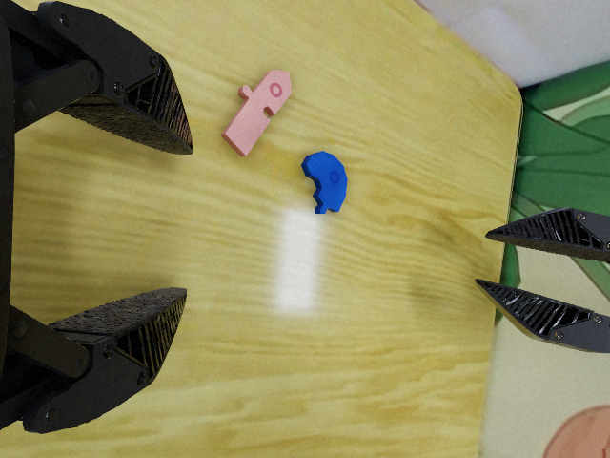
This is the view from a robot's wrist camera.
[request] Work out which of the spot at pixel [435, 344] and the spot at pixel [238, 337] is closer to the camera.
[reply] The spot at pixel [238, 337] is nearer the lens.
[request] what depth is the spot at pixel [30, 115] at
[reply] Close to 9.1 centimeters.
[request] Would you say the spot at pixel [134, 174] is behind the spot at pixel [321, 280], depth-wise, from the camera's view? Write 1 for yes and 0 for no.
[reply] 0
[request] In this image, which is closer: the spot at pixel [460, 220] or the spot at pixel [186, 24]?
[reply] I'd say the spot at pixel [186, 24].
[request] Find the distance between the spot at pixel [460, 220] and the spot at pixel [238, 337].
[reply] roughly 26.8 centimeters
[request] Give the 3D distance separating the spot at pixel [30, 115] and the spot at pixel [321, 280].
[reply] Around 24.0 centimeters, point to point.
